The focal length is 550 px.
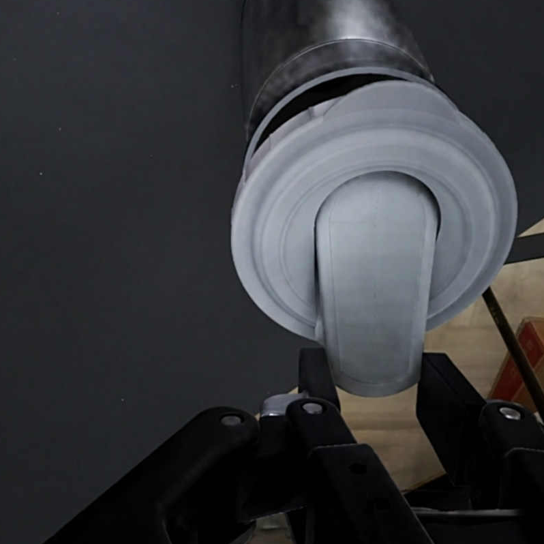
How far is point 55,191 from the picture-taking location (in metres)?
0.454

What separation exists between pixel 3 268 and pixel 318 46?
40.9cm

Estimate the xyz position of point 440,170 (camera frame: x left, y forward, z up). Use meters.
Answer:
(-0.046, 0.151, 0.028)

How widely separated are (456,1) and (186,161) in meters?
0.224

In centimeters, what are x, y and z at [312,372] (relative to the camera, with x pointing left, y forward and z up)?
(-1.1, 14.7, -2.7)

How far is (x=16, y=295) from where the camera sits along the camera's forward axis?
520 mm

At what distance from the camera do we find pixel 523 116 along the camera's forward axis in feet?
1.374

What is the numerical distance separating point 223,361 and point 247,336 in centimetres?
4.5

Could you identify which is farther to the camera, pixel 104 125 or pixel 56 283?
pixel 56 283

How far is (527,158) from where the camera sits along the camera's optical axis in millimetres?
440

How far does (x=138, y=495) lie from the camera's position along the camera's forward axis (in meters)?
0.091

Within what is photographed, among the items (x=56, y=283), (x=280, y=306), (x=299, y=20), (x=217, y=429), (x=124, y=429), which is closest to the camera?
(x=217, y=429)

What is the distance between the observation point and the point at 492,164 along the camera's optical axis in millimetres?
154

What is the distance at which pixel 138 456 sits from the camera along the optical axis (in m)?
0.676

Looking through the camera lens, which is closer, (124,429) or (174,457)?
(174,457)

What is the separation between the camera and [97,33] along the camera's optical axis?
0.379 meters

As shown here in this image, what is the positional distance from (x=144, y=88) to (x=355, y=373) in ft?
1.027
